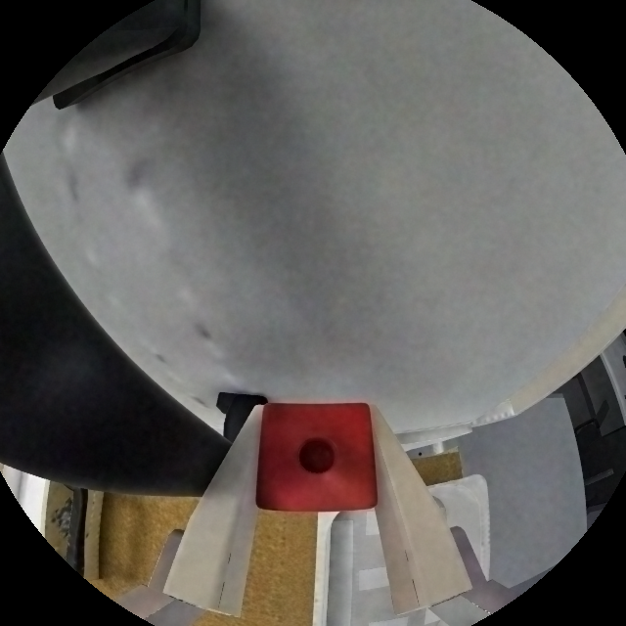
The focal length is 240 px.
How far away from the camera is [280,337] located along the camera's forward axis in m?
0.091

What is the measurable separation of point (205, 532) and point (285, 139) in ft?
0.270

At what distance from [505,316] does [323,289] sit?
7.9cm

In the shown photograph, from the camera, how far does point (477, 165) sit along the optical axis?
0.040 meters

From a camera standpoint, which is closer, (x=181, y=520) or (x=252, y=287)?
(x=252, y=287)

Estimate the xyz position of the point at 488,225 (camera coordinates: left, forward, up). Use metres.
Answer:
(-0.049, 0.051, 0.024)

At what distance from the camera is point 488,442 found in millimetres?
558

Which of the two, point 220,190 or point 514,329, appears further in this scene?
point 514,329

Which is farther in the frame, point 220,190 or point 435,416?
point 435,416

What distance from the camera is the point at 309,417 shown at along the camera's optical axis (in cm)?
6.8

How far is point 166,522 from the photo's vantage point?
0.280 metres

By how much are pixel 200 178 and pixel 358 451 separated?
0.082m

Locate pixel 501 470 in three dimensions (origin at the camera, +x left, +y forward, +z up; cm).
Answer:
(-60.2, 48.6, -50.5)

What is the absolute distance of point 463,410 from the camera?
0.580 feet

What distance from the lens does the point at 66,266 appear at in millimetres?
61

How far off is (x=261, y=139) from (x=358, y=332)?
7.0 cm

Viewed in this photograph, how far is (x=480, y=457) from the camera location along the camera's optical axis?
1.742 feet
